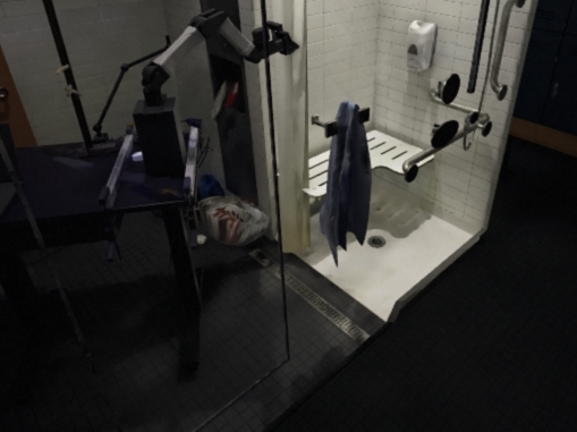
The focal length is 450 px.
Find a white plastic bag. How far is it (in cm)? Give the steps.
Location: (221, 225)
Edge pixels: (233, 196), (233, 244)
Apparent size = 244 - 196 = 48 px
Actual size ~ 29.7 cm
Depth = focal length * actual size / apparent size = 450 * 29.7 / 48 = 278.4 cm
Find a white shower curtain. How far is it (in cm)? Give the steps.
Location: (290, 69)
Edge pixels: (275, 75), (307, 74)
Apparent size = sqrt((307 - 275)**2 + (75 - 74)**2) = 32 px
Actual size ~ 15.4 cm
Depth = focal length * actual size / apparent size = 450 * 15.4 / 32 = 216.6 cm
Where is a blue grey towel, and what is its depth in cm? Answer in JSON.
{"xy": [349, 172], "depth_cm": 172.6}
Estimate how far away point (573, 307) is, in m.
2.401
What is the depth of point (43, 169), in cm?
175.2
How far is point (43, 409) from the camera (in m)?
1.878
